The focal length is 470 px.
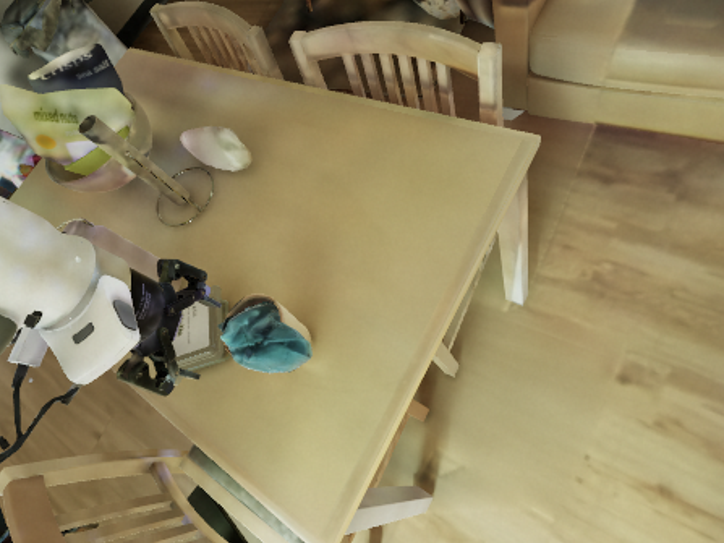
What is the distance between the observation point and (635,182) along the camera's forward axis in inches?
58.83

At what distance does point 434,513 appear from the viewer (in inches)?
53.07

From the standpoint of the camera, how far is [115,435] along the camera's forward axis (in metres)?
1.77

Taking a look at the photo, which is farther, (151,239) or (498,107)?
(151,239)

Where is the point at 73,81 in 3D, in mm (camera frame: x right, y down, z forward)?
(-649, -429, 990)

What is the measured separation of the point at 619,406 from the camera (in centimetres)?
130.0

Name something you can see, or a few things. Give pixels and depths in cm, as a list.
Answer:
- teal cloth (264, 344): 68.8 cm
- dining chair (28, 529): 75.7 cm
- cylinder (117, 151): 87.3 cm
- wooden chair (319, 47): 99.7 cm

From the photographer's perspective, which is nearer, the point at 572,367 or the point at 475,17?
the point at 572,367

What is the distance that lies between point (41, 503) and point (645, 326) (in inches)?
56.84

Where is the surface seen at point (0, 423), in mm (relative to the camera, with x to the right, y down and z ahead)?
(-1543, 638, 1984)

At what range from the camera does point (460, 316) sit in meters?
1.32

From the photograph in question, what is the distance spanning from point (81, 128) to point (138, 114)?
24.5 centimetres

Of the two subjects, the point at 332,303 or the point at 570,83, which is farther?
the point at 570,83

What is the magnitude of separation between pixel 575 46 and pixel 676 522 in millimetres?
1207

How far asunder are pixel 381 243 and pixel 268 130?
0.43 m

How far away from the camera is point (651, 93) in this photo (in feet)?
4.33

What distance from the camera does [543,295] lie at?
1.46 m

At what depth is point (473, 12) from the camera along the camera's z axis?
6.052 feet
